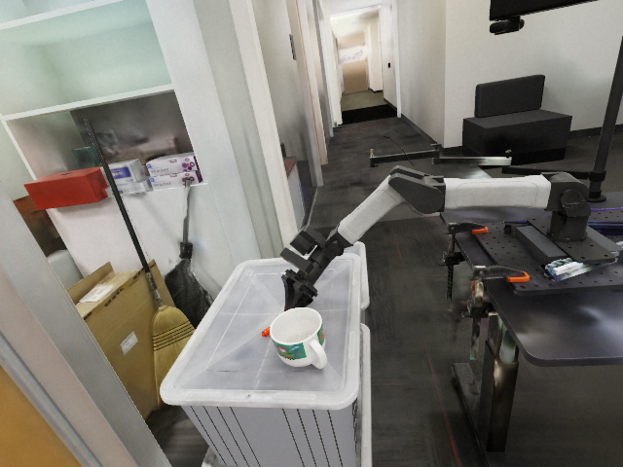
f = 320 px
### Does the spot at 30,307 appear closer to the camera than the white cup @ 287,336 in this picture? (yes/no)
Yes.

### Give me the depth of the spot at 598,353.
0.490 m.

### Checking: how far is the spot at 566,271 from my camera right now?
0.621 m.

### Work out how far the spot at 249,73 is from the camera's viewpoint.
1.574 m.

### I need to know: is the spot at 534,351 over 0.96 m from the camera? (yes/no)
No.

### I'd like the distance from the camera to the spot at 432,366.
1.391 m.

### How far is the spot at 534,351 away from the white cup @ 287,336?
0.498 m.

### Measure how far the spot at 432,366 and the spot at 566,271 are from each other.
0.916 m.

